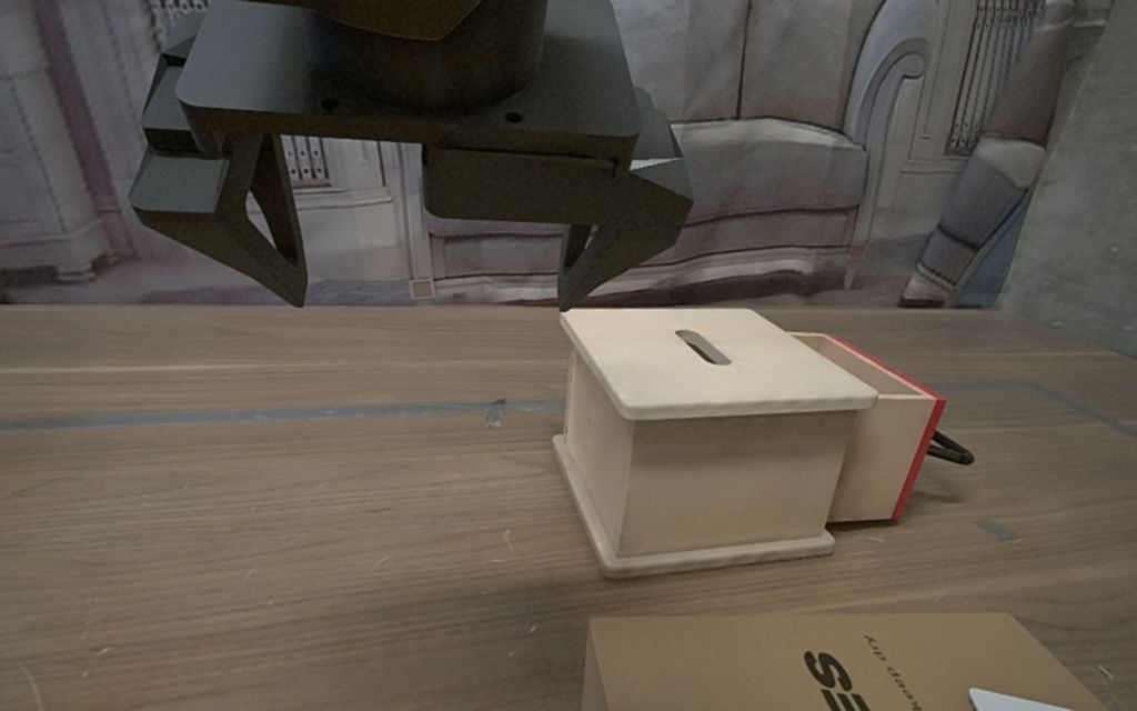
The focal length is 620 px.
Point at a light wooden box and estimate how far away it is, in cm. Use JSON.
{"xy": [649, 404], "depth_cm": 30.7}
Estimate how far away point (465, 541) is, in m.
0.37
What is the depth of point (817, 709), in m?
0.18
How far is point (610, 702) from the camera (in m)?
0.18
